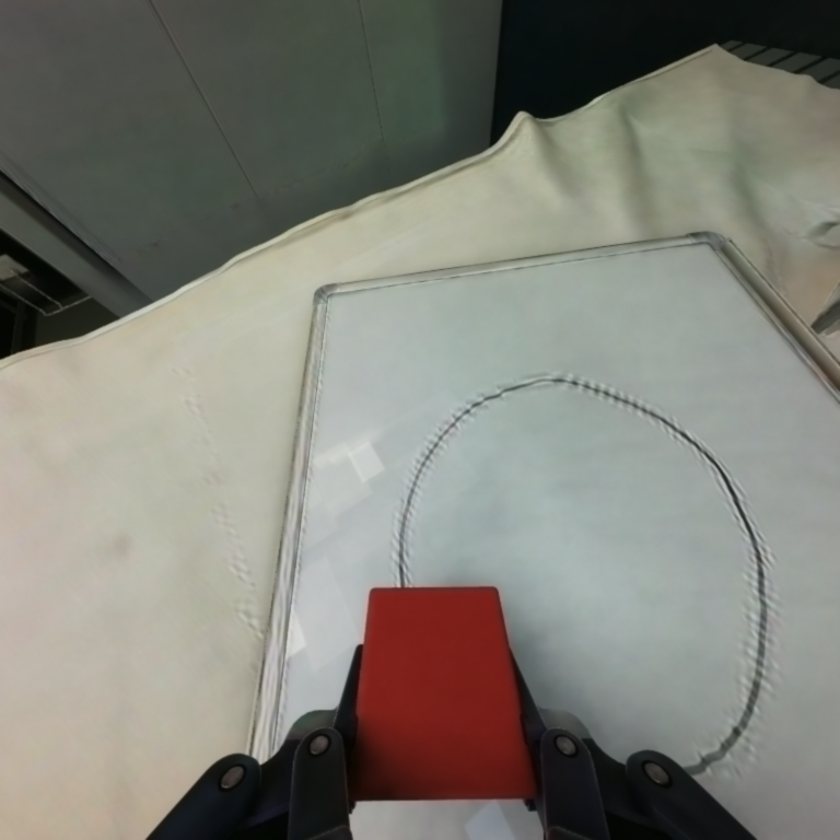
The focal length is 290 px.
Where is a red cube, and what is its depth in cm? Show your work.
Position in the image: (459, 697)
Edge pixels: (357, 694), (518, 692)
Size in pixels = sqrt((518 - 357)^2 + (694 - 692)^2) = 161 px
Real size: about 4.9 cm
Distance = focal length * real size / size in pixels = 290 * 4.9 / 161 = 8.8 cm
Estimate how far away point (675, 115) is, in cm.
40.3
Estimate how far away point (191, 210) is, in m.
0.732
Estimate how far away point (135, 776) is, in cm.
15.9
